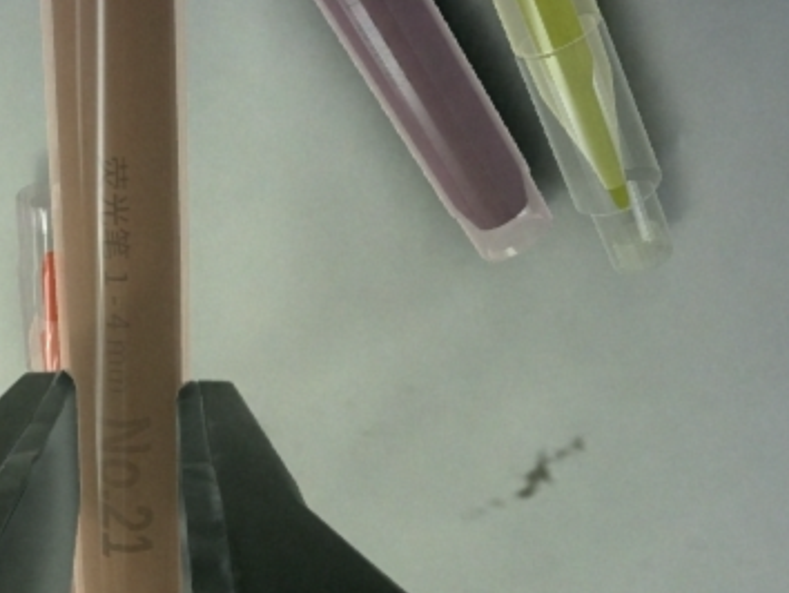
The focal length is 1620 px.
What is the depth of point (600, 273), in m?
0.21
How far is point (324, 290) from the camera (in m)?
0.22
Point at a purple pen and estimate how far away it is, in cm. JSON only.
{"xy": [397, 34], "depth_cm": 18.6}
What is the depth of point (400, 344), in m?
0.22
